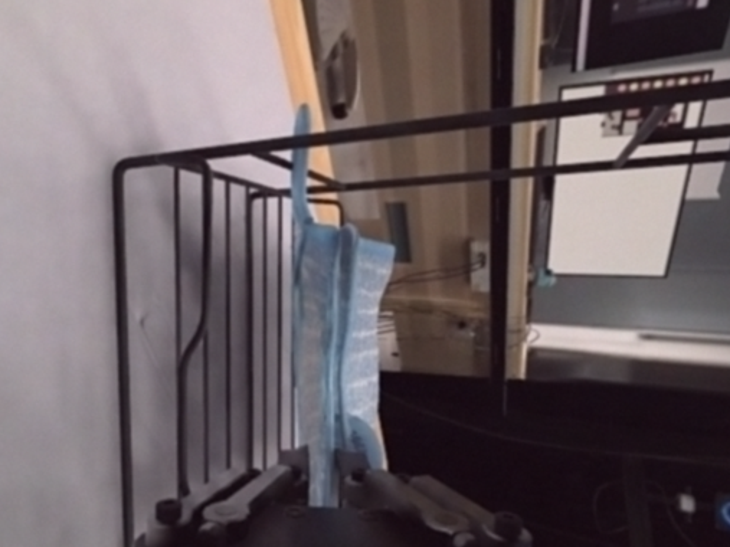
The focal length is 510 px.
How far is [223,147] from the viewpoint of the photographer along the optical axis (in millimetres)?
180

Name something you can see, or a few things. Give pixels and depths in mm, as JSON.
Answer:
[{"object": "black wire rack", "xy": [552, 110], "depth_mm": 151}]

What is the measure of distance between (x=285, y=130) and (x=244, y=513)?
279 mm

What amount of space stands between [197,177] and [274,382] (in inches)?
5.89

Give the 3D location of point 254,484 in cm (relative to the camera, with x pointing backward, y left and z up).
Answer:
(-12.9, 3.0, -5.7)

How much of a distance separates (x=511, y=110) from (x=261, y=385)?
0.747 feet

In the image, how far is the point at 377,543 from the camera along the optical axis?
11.6 centimetres

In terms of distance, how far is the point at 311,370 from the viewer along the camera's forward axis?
0.245 m

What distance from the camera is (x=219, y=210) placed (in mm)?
269

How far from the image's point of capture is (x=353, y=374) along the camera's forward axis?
256 millimetres

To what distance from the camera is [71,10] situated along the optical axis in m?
0.178

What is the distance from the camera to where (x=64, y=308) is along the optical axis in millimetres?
172

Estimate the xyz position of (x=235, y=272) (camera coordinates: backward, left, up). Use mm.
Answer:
(-285, 76, 0)

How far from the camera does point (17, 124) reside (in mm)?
156

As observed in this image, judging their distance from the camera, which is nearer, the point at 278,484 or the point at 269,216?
the point at 278,484

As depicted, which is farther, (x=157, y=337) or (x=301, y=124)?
(x=157, y=337)

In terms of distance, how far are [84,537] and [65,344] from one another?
79mm

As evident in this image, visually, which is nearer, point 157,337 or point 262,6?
point 157,337
